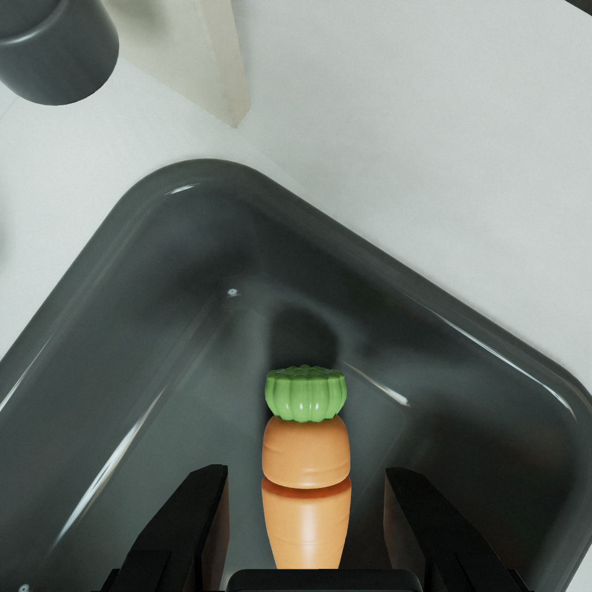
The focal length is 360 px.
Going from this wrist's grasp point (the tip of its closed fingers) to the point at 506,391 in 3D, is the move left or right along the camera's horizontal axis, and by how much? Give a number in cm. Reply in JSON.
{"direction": "right", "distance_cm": 6.8}

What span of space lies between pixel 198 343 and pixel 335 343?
65 millimetres

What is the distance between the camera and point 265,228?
12.4 centimetres

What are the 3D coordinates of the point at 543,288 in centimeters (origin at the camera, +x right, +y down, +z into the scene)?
(8.0, -0.2, 11.6)

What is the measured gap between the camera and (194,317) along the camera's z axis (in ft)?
0.550

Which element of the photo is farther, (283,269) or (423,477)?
(283,269)

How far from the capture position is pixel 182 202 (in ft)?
0.392

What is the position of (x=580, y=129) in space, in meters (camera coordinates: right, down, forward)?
(0.097, -0.057, 0.121)

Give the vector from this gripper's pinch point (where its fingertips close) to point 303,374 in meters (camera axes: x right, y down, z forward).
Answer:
(-0.001, -0.035, 0.020)

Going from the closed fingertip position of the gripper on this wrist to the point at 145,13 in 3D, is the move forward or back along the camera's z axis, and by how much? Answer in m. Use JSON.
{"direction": "back", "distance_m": 0.029}

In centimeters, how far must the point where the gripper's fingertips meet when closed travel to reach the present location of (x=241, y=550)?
7.3

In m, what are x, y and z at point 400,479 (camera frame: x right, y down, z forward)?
(0.031, 0.055, 0.107)

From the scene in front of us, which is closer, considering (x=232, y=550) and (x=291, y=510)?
(x=291, y=510)

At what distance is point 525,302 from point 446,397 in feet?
0.187

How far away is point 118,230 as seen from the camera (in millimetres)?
113

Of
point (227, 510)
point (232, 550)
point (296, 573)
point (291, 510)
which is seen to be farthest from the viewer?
point (232, 550)

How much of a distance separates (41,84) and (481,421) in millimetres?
163

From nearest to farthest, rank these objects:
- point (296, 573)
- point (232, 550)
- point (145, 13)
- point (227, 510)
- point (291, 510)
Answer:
point (296, 573) → point (145, 13) → point (227, 510) → point (291, 510) → point (232, 550)

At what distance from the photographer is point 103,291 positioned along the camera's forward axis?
11.6 cm

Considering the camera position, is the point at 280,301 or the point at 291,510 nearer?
the point at 291,510

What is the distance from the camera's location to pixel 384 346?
0.492 feet

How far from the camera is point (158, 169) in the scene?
0.117 m

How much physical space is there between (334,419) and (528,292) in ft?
0.272

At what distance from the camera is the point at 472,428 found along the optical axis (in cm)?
14.5

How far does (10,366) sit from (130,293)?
4.0 cm

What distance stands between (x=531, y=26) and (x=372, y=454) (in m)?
0.179

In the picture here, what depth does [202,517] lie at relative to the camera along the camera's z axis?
90 millimetres
